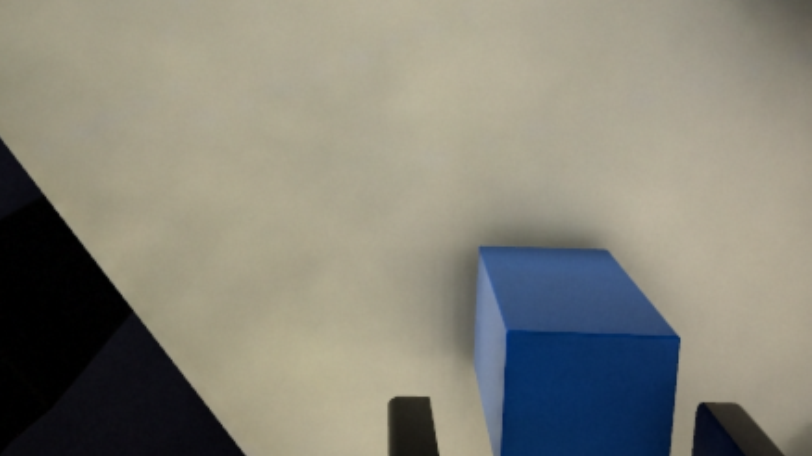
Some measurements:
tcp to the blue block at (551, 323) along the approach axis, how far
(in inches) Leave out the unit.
0.4

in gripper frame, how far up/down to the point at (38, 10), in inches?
up by 2.8

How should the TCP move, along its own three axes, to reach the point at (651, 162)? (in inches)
right by 1.2, up by 1.5 and forward by 2.6

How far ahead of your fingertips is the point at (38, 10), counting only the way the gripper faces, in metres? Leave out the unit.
0.068

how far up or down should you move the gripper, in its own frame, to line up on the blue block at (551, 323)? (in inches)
up by 0.7

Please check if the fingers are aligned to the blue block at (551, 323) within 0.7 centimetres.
No.

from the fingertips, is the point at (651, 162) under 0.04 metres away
No.

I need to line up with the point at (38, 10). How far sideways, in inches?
left by 4.2

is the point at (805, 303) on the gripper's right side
Yes.

